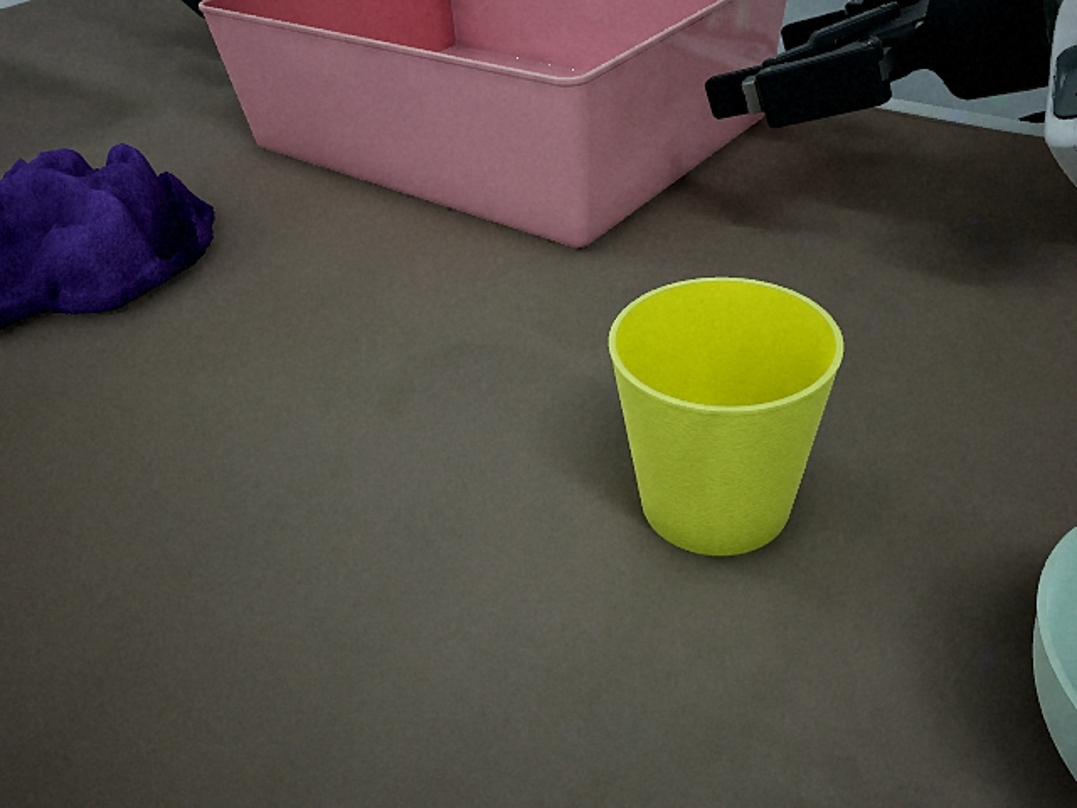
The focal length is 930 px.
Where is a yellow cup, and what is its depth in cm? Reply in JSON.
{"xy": [714, 448], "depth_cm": 29.8}
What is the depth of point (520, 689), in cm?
30.6
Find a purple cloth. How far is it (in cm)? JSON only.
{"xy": [120, 224], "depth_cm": 51.0}
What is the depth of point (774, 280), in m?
0.485
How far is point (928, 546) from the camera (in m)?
0.338
